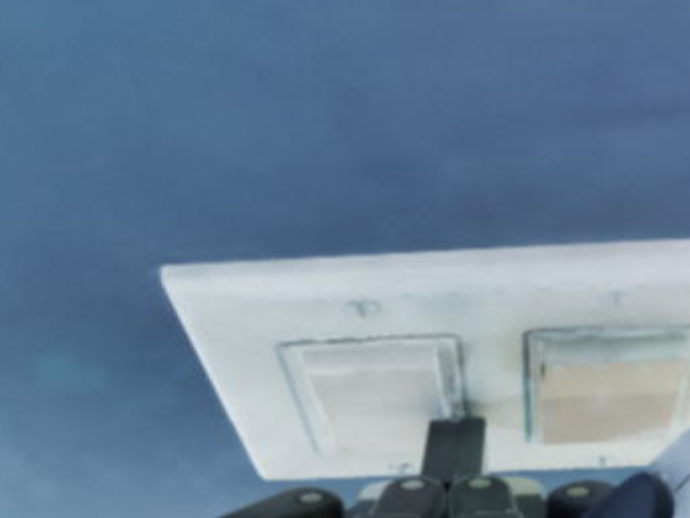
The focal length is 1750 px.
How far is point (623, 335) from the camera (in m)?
0.33
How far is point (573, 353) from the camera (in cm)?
33.0
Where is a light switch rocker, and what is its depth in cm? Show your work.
Pixel: (342, 381)
Opposite edges: (319, 403), (442, 396)
Apparent size = √((442 - 319)² + (403 - 396)²) = 123 px
True size ≈ 2.5 cm
Distance = focal length × true size / apparent size = 1750 × 2.5 / 123 = 35.6 cm
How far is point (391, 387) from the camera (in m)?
0.34
